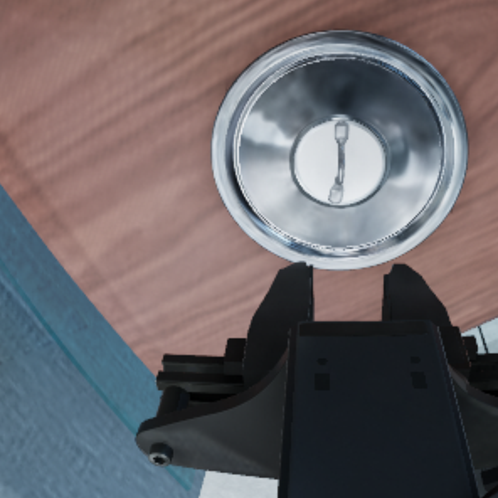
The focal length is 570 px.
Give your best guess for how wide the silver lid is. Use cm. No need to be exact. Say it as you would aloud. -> ten centimetres
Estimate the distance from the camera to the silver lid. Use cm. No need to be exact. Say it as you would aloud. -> twenty-one centimetres
